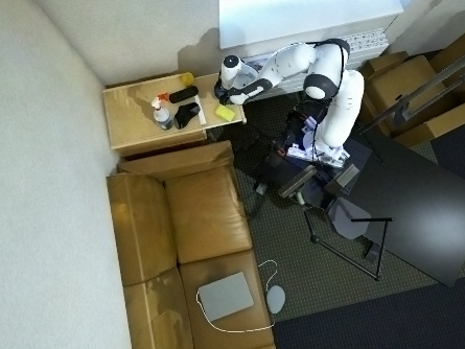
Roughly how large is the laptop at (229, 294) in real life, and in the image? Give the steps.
True size ≈ 30.4 cm
Endpoints: (202, 305), (248, 287)
Size in pixels = √((248 - 202)² + (305 - 287)²) = 49 px
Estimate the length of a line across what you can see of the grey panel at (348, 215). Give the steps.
True size ≈ 18.5 cm
Endpoints: (337, 234), (355, 205)
Size in pixels = √((355 - 337)² + (234 - 205)²) = 34 px
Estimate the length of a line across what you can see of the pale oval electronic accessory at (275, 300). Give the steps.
True size ≈ 20.7 cm
Endpoints: (275, 285), (275, 313)
Size in pixels = 313 - 285 = 28 px
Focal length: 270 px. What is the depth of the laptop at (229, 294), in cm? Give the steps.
Depth = focal length · true size / size in pixels = 270 · 30.4 / 49 = 167.5 cm
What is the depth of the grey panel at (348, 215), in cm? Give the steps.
Depth = focal length · true size / size in pixels = 270 · 18.5 / 34 = 146.9 cm
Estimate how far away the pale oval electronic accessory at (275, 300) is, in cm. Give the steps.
Depth = focal length · true size / size in pixels = 270 · 20.7 / 28 = 199.6 cm
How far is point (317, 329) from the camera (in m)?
2.084
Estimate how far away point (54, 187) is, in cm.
96.6
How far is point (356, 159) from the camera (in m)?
1.560
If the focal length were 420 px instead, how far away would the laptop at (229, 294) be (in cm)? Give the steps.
Depth = focal length · true size / size in pixels = 420 · 30.4 / 49 = 260.6 cm
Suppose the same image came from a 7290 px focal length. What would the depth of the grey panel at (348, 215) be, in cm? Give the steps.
Depth = focal length · true size / size in pixels = 7290 · 18.5 / 34 = 3966.6 cm
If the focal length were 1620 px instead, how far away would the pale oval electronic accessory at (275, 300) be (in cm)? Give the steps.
Depth = focal length · true size / size in pixels = 1620 · 20.7 / 28 = 1197.6 cm
